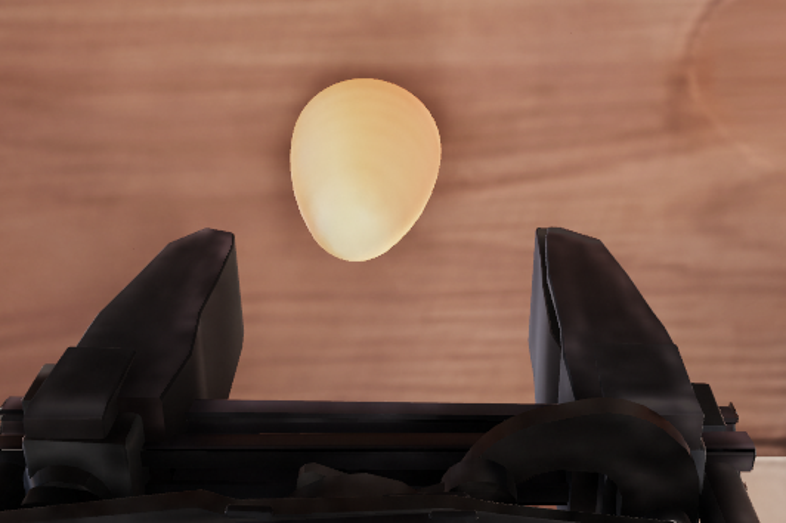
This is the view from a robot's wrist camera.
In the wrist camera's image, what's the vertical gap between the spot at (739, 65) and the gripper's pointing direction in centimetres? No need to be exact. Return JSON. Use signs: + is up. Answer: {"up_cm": 2}
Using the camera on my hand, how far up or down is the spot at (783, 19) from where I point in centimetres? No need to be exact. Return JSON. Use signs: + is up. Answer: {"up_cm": 3}
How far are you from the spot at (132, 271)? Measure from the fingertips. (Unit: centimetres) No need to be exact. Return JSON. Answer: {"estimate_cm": 10}
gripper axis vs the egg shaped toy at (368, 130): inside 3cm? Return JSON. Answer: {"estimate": true}
